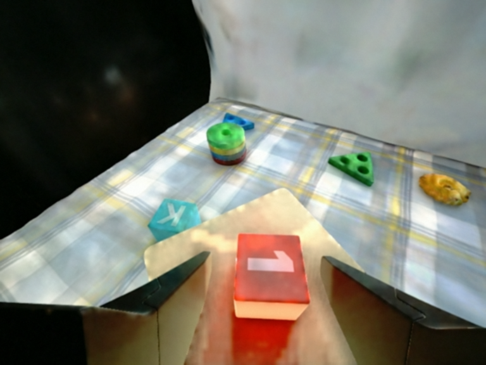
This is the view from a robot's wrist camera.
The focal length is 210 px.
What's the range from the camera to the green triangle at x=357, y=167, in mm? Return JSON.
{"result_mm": 235}

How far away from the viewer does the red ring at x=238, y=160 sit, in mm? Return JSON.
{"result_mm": 249}

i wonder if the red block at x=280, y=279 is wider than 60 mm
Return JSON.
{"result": false}

